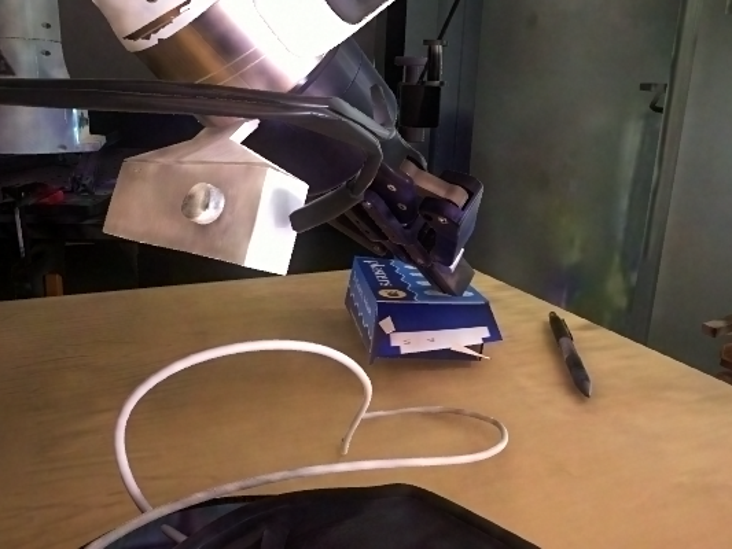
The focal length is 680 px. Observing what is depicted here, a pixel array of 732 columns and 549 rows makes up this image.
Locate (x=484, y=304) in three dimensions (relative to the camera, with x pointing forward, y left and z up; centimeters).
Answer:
(41.0, -7.2, -1.8)

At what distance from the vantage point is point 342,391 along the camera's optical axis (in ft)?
1.25

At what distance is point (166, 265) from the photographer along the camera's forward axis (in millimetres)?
1703

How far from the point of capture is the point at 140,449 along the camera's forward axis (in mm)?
318

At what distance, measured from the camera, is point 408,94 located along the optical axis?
423 millimetres

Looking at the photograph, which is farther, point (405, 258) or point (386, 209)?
point (405, 258)

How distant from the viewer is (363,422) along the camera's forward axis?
1.147 ft

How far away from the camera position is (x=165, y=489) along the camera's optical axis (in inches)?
11.34

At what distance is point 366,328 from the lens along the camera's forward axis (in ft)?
1.40

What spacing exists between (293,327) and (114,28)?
0.24m

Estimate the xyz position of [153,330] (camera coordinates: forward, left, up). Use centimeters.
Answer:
(46.4, 14.3, -3.7)

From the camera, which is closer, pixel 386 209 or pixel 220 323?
pixel 386 209

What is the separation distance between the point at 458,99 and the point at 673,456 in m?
2.11

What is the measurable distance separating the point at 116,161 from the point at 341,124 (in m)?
1.10

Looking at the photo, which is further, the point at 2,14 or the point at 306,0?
the point at 2,14

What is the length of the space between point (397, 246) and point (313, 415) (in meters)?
0.11

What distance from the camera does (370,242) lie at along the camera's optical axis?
0.41 metres
